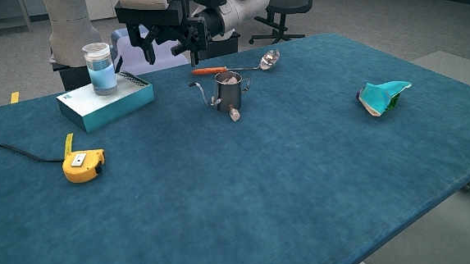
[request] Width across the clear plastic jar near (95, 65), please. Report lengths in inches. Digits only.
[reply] 2.1
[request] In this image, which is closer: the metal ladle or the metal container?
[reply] metal container
